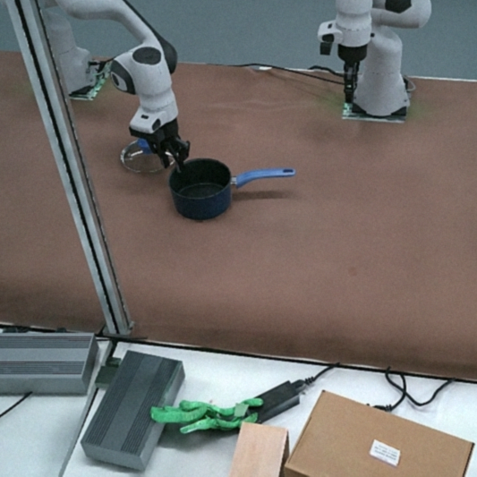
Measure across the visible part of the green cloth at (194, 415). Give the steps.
True size ≈ 21.0 cm
Opposite edges: (151, 417), (257, 414)
Size in pixels = √((257 - 151)² + (417 - 414)²) = 106 px
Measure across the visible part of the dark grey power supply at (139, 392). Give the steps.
True size ≈ 23.3 cm
Opposite edges: (110, 462), (156, 355)
Size in pixels = √((156 - 110)² + (462 - 355)²) = 116 px
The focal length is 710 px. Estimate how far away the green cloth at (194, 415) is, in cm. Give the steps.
Distance from the camera = focal length · true size / size in pixels = 710 · 21.0 / 106 = 140.7 cm
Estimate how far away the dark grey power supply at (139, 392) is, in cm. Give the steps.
Distance from the camera = focal length · true size / size in pixels = 710 · 23.3 / 116 = 142.6 cm
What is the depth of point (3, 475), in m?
1.399
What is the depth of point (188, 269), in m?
1.782
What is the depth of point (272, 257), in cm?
180.6
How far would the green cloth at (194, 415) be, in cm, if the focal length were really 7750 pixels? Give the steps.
Distance from the camera = focal length · true size / size in pixels = 7750 · 21.0 / 106 = 1535.4 cm
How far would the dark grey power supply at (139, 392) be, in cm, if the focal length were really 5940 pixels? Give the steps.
Distance from the camera = focal length · true size / size in pixels = 5940 · 23.3 / 116 = 1193.1 cm
